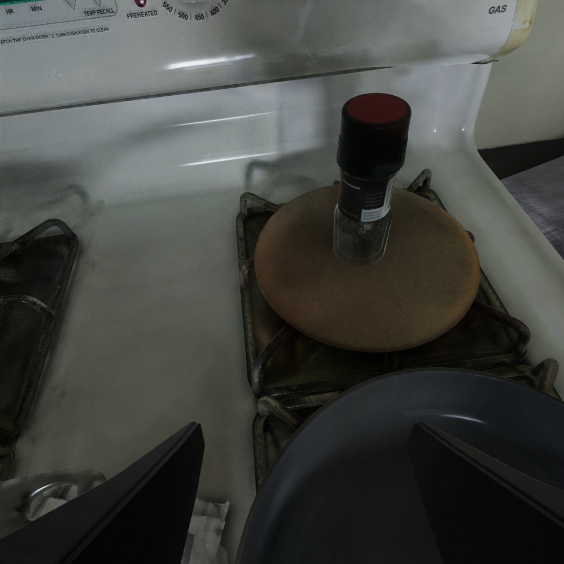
How far is the brown round trivet at pixel x=426, y=301 from me, looking through this camera in millimetres? Answer: roughly 280 millimeters
Order the spot at x=286, y=220 and the grate at pixel x=517, y=327 by distance to the camera: which is closest? Answer: the grate at pixel x=517, y=327
how far between the bottle at pixel x=356, y=247 and the grate at pixel x=517, y=327
Give it in millimetres. Answer: roughly 129 millimeters
